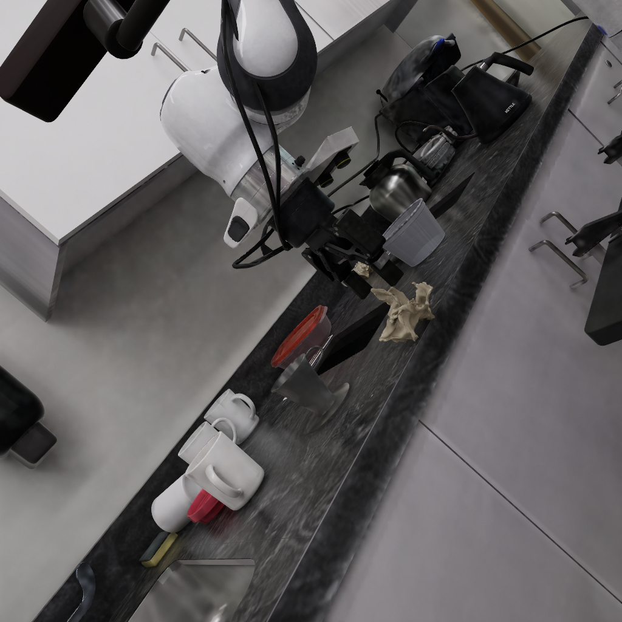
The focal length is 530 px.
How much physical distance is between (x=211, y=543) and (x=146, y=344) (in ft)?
1.697

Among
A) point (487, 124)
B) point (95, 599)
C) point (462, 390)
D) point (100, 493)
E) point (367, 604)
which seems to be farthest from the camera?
point (487, 124)

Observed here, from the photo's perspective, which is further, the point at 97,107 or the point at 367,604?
the point at 97,107

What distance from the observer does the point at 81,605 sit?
857mm

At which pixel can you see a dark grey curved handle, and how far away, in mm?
[88, 576], 882 mm

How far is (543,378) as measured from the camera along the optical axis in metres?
0.767

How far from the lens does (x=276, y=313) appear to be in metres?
1.332

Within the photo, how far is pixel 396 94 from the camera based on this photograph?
5.735 feet

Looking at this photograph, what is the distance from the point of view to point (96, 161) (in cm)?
87.4

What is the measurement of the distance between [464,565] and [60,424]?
2.529ft

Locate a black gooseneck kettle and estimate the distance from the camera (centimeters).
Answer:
(507, 103), 123.4 centimeters

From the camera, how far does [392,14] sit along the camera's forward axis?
2.047 metres

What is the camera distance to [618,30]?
638 mm

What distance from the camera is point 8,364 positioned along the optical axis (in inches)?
39.43

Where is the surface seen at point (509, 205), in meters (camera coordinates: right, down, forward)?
(0.329, -0.175, 0.877)

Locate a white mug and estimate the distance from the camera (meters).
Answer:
(227, 482), 0.739 meters

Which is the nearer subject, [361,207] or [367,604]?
[367,604]

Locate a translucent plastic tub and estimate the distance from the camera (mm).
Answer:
(416,245), 950 mm

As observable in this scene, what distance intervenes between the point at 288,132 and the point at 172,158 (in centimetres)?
72.4

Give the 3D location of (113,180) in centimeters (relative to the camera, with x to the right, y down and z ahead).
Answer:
(-32.6, -21.6, 87.6)

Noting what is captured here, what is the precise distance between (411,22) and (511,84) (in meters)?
0.768

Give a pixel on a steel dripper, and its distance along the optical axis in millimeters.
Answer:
[290,386], 729 millimeters
